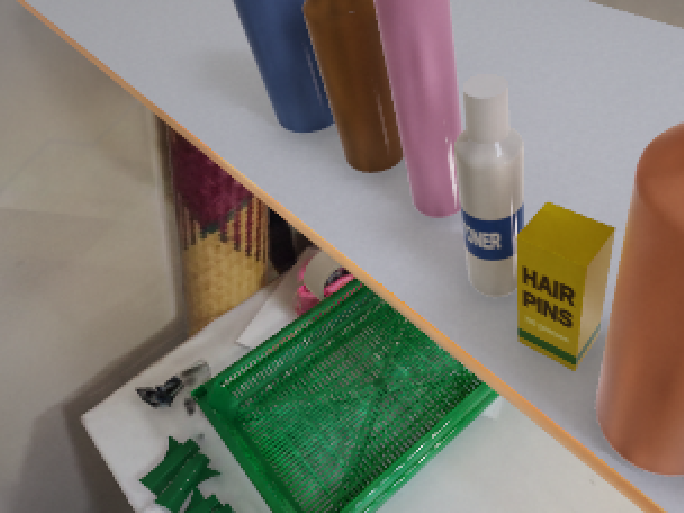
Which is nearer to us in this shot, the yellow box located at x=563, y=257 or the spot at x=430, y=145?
The yellow box located at x=563, y=257
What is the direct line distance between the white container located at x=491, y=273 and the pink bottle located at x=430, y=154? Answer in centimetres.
6.7 cm
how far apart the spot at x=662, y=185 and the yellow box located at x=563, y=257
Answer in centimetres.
6.8 cm
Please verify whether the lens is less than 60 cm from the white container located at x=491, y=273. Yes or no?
Yes
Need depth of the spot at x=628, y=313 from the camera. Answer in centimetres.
14.8 cm
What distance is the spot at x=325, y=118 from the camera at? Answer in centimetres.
38.0 cm
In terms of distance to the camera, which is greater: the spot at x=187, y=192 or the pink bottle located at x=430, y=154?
The spot at x=187, y=192
